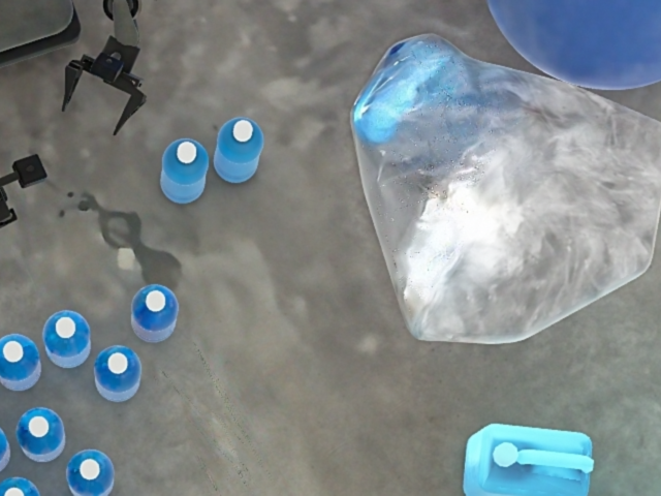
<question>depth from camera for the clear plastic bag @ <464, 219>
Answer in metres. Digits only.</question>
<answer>4.13</answer>
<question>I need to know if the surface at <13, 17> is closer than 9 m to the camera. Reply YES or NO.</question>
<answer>YES</answer>
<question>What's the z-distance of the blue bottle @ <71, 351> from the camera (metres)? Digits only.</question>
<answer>3.99</answer>
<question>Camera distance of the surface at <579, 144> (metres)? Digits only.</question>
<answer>4.15</answer>
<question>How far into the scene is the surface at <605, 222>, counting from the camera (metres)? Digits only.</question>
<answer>4.07</answer>
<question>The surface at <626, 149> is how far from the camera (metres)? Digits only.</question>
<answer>4.15</answer>
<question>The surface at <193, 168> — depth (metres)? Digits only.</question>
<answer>4.04</answer>
